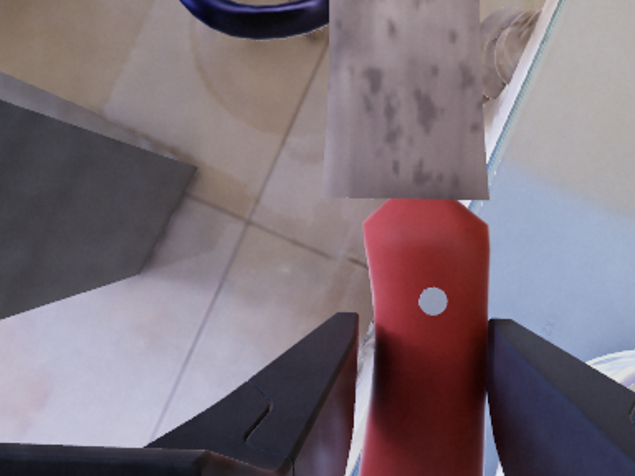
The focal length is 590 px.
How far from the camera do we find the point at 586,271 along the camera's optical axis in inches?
8.97

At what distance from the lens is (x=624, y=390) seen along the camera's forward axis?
0.072 m

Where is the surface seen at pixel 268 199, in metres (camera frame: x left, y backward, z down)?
(0.056, -0.701, -0.046)

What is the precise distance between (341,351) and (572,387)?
0.032m

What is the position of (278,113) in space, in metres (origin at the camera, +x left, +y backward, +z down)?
(0.044, -0.697, -0.146)

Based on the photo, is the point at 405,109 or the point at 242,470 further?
the point at 405,109

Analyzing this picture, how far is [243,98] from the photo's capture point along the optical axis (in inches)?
27.43

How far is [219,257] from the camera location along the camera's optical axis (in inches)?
27.77

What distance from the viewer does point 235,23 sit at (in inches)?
11.90

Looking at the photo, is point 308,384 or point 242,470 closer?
point 242,470

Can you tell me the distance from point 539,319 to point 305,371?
0.579 ft

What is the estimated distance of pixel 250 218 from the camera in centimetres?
70.3

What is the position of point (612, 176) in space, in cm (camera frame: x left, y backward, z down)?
(-11.8, -22.6, -2.5)

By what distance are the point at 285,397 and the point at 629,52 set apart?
221mm

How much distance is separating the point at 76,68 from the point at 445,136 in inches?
27.03

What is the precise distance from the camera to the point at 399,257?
3.92 inches

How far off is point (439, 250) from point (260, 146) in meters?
0.616

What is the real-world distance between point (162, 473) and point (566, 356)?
67 millimetres

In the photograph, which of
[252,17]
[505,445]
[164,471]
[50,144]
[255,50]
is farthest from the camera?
[255,50]

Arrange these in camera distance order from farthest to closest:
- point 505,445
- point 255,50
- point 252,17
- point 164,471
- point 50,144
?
point 255,50
point 50,144
point 252,17
point 505,445
point 164,471

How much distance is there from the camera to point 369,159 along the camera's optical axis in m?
0.106

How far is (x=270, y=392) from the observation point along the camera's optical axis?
7.1cm

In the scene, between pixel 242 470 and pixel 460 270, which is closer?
pixel 242 470
